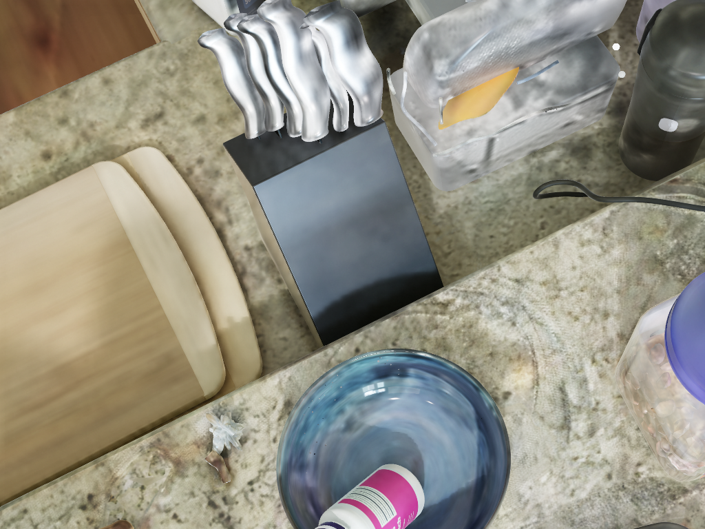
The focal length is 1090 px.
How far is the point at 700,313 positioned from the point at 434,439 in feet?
0.846

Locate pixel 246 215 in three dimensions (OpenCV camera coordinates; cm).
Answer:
(-11.4, -5.3, 116.7)

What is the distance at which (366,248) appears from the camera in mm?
1001

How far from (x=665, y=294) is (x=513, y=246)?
0.196 metres

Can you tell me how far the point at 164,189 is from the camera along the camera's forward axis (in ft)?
3.833

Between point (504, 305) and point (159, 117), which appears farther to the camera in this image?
point (159, 117)

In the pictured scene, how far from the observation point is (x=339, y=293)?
1013 millimetres

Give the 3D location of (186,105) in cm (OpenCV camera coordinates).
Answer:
(-18.7, -18.0, 122.8)

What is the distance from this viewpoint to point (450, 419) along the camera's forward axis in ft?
3.057

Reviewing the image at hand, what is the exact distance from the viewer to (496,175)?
3.820 feet

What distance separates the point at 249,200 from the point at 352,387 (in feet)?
0.739

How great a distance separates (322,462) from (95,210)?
400 millimetres

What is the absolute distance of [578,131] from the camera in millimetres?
1179

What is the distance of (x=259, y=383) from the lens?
0.972 m

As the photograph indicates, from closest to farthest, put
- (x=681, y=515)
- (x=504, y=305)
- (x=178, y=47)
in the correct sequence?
(x=681, y=515) < (x=504, y=305) < (x=178, y=47)

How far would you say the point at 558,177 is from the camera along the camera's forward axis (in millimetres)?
1158

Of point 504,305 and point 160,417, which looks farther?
point 160,417
